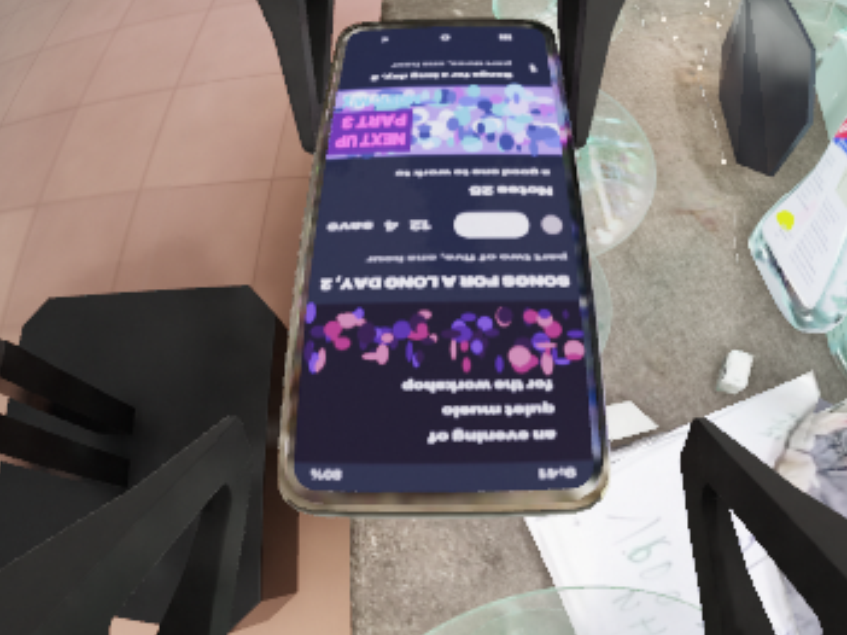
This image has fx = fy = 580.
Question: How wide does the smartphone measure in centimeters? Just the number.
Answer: 7.2

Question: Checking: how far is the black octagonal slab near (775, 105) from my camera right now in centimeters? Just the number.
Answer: 36.0

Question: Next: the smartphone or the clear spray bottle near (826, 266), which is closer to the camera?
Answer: smartphone

